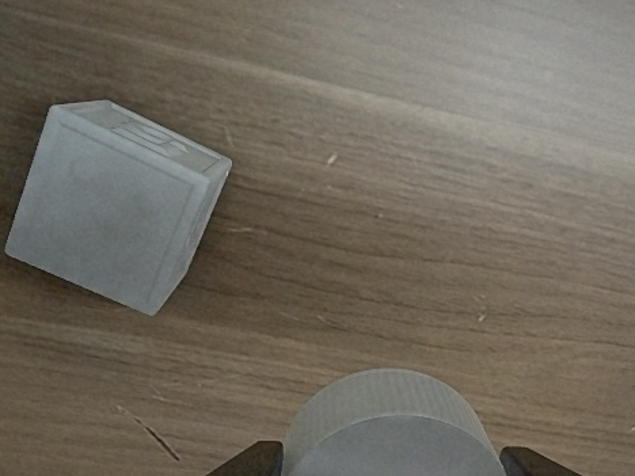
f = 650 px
1. If I'm the end effector, what's the offset to the white cube from my fingertips? Answer in inches.
3.3 inches to the left, 1.0 inches up and 4.6 inches forward
